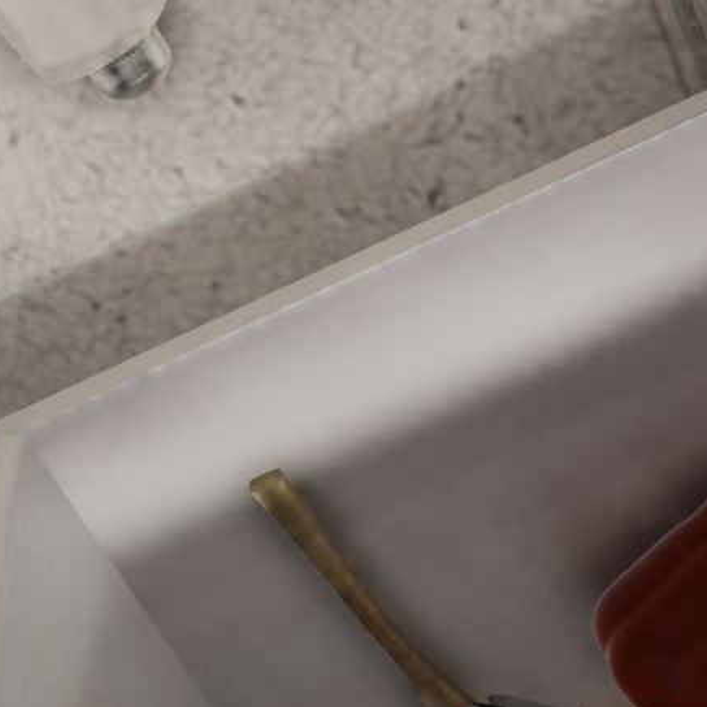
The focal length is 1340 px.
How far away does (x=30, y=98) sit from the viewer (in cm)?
36.7

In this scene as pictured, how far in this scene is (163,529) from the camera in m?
0.298

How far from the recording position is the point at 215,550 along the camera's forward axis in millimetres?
303

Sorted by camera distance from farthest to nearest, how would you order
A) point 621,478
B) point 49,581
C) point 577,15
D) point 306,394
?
point 577,15 > point 621,478 > point 306,394 > point 49,581

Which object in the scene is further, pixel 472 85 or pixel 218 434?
pixel 472 85

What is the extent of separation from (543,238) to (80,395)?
10.2 centimetres

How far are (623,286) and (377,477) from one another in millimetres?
68

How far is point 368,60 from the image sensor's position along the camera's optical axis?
0.374m

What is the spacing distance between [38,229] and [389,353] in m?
0.147

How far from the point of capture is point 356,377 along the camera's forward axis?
28.6 cm

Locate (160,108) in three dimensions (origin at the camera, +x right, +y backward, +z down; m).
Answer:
(-0.054, -0.373, -0.069)

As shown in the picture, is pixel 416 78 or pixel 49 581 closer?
pixel 49 581

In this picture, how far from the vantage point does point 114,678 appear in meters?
0.273

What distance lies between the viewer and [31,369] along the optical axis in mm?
408

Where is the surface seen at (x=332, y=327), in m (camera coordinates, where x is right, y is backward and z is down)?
(-0.004, -0.279, -0.005)

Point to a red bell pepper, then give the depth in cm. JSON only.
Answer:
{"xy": [702, 642], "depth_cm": 27.4}

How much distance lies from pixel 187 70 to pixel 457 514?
148 mm

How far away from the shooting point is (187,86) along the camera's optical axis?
1.217 ft
